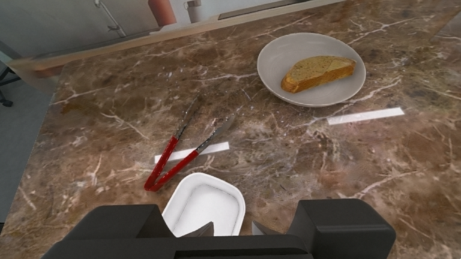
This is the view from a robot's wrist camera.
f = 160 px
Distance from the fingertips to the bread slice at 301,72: 14.6 inches.
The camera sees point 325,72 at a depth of 15.2 inches.
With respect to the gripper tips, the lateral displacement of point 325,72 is 8.7 inches to the right.
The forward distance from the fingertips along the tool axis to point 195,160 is 7.8 inches.
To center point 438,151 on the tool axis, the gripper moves 15.8 inches to the right and 0.9 inches down.
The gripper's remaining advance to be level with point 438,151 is 6.9 inches.
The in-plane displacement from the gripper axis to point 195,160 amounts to 3.0 inches to the left and 2.2 inches down.
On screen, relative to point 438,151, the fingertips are lower.
